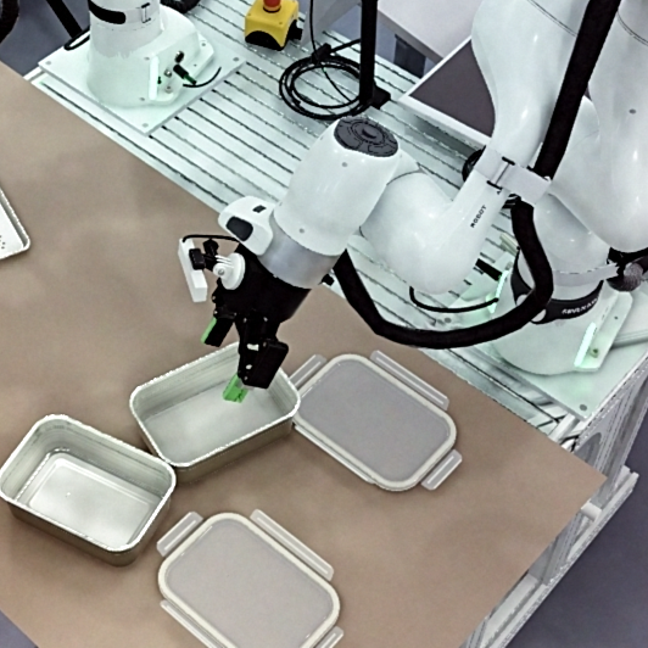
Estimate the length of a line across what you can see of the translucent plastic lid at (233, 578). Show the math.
Actual size: about 19.3 cm
Edge pixels: (158, 578), (331, 578)
Apparent size = 331 - 158 = 173 px
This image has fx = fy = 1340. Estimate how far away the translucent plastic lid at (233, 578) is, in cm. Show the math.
Distance = focal length * actual size / apparent size = 1340 * 19.3 / 173 = 149.5 cm
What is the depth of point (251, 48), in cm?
229.1
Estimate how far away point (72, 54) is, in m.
2.26
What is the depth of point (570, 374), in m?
1.84
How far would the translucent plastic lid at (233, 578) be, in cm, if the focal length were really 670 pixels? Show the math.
Distance = focal length * actual size / apparent size = 670 * 19.3 / 173 = 74.7 cm
